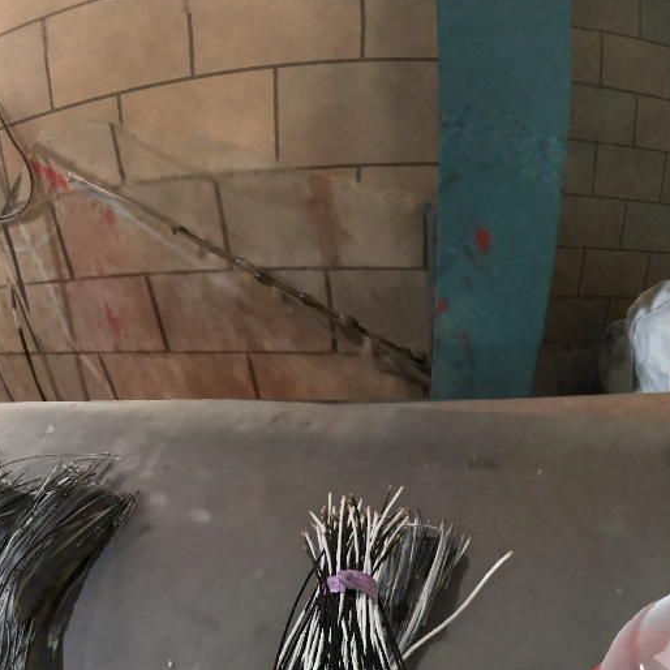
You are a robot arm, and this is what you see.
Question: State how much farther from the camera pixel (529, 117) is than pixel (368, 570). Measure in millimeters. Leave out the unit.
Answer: 213

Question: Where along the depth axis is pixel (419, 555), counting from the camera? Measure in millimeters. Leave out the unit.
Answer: 285

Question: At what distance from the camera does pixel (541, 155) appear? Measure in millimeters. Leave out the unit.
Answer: 489

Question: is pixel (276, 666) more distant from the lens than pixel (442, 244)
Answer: No.

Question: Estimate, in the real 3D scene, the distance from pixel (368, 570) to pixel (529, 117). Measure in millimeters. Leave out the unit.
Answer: 470

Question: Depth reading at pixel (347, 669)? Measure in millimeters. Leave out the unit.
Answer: 206

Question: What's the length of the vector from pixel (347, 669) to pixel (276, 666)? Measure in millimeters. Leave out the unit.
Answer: 39

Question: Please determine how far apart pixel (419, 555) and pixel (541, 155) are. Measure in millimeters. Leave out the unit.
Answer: 435

